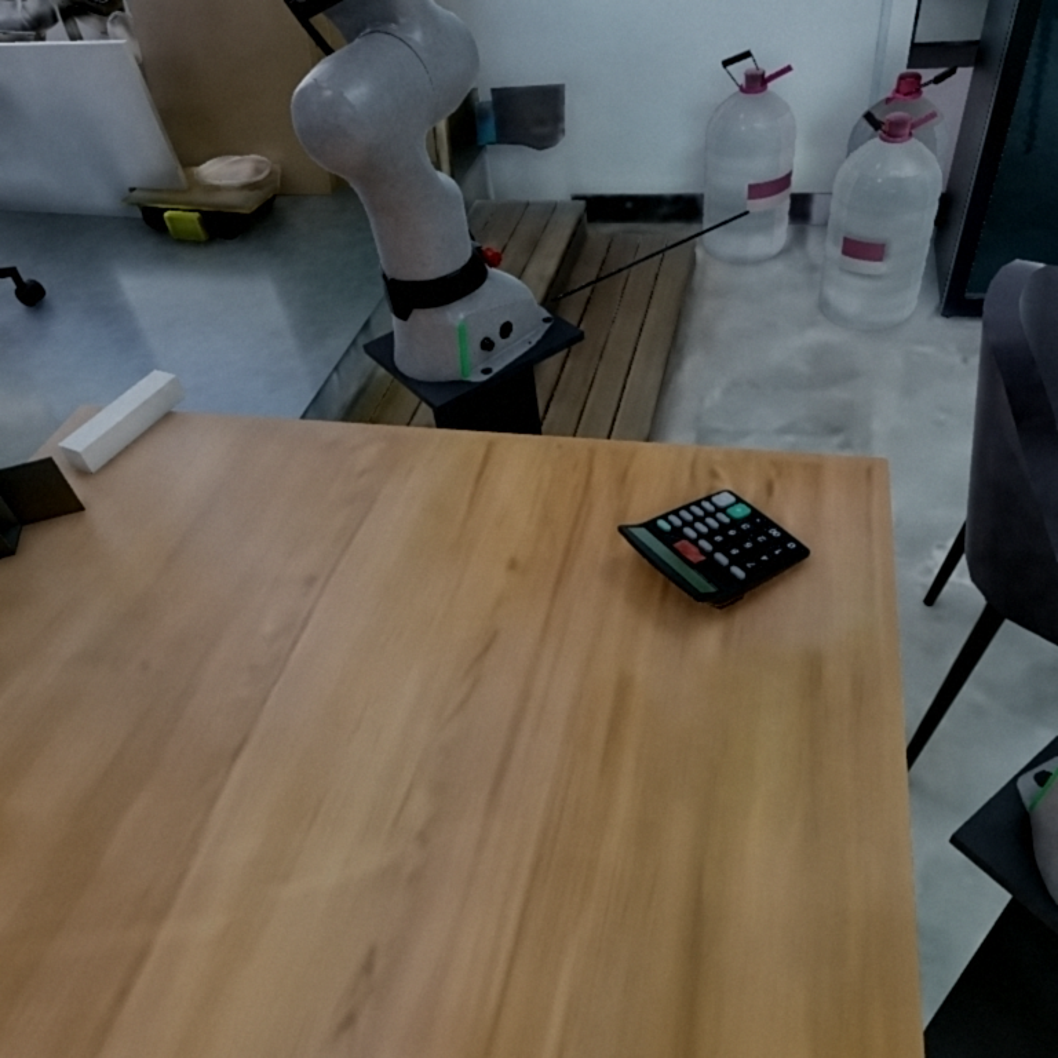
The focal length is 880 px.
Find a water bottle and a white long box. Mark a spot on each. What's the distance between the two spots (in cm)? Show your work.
Water bottle: at (766, 152), depth ~ 246.9 cm
White long box: at (128, 419), depth ~ 109.0 cm
Offset across the image ~ 148.9 cm
Depth offset = 246.9 - 109.0 = 137.9 cm
Distance = sqrt(offset across the image**2 + depth offset**2) = sqrt(148.9**2 + 137.9**2) = 202.9 cm
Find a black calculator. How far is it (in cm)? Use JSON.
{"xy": [697, 543], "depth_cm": 83.3}
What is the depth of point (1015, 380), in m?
0.901
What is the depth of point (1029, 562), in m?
1.032
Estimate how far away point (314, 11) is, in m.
0.877
